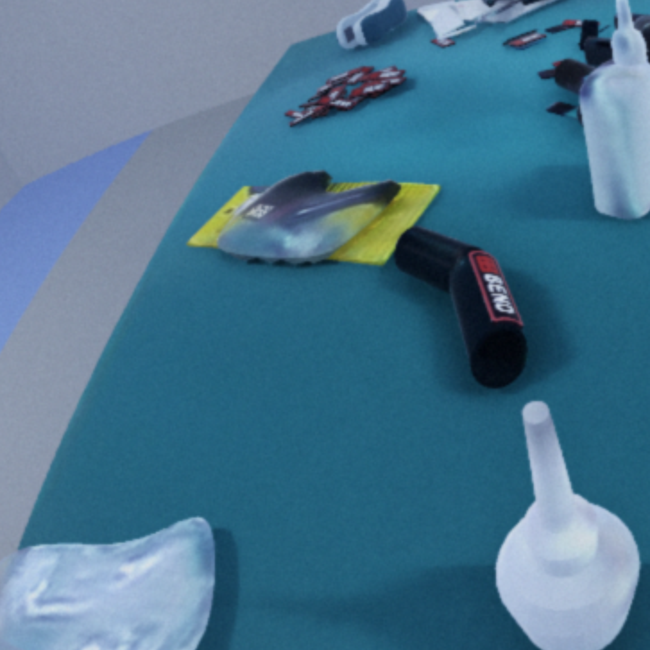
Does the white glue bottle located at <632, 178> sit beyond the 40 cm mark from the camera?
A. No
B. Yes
A. No
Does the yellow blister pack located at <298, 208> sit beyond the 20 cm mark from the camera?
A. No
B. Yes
B. Yes
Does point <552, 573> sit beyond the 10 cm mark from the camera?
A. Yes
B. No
B. No
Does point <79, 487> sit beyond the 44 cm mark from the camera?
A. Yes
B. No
B. No
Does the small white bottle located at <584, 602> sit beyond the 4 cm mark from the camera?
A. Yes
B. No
A. Yes
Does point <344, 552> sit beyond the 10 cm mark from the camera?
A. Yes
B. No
A. Yes
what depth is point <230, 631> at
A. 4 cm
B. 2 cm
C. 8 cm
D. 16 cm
D. 16 cm
